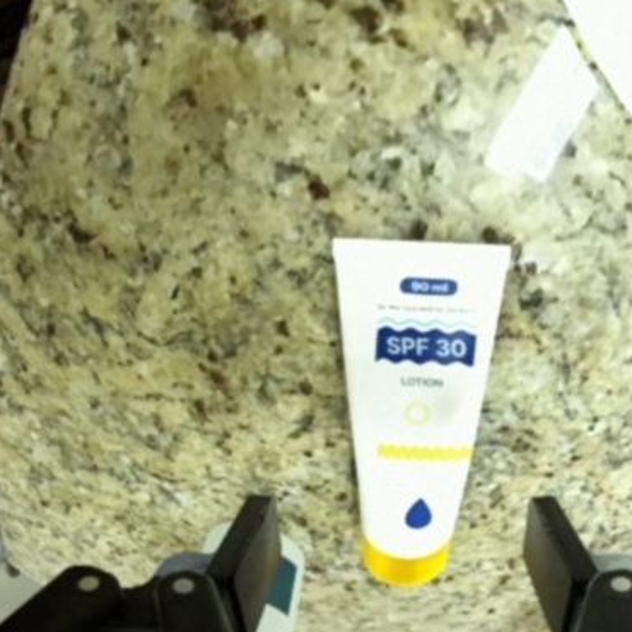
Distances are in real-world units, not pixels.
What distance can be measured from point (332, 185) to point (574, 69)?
90mm

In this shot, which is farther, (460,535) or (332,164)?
(460,535)

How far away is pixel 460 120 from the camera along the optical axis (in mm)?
138

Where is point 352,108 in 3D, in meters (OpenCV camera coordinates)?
(0.010, -0.066, 0.142)

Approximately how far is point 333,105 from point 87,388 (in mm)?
175

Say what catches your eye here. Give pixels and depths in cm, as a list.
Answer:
- white tube [397, 407]: 17.1 cm

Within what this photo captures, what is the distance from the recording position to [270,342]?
187 millimetres

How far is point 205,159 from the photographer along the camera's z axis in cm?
15.8

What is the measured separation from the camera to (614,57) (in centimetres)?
20.1

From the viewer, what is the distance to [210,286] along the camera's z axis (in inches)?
7.09

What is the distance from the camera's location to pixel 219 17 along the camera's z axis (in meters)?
0.13

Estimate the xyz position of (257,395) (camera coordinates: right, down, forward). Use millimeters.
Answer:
(-25, 34, 201)

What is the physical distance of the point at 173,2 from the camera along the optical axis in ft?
0.44

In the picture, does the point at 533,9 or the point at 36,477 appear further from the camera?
the point at 36,477

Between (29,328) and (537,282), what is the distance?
22.7 cm

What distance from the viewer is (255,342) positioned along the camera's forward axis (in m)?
0.19

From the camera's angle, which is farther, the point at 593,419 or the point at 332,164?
the point at 593,419

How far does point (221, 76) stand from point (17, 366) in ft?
0.61
